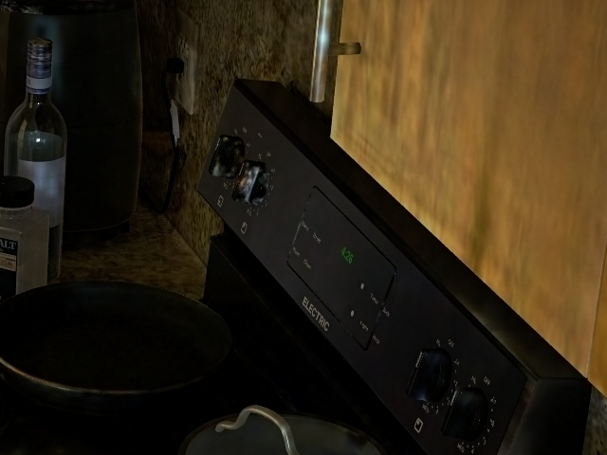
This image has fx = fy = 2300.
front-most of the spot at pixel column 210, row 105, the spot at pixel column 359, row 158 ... the spot at pixel column 359, row 158
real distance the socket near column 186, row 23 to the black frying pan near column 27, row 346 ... 0.6 metres
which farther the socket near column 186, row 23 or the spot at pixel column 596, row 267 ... the socket near column 186, row 23
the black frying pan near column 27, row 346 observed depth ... 2.6 metres
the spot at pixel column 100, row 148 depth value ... 2.9 metres
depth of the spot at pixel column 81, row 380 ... 2.5 metres
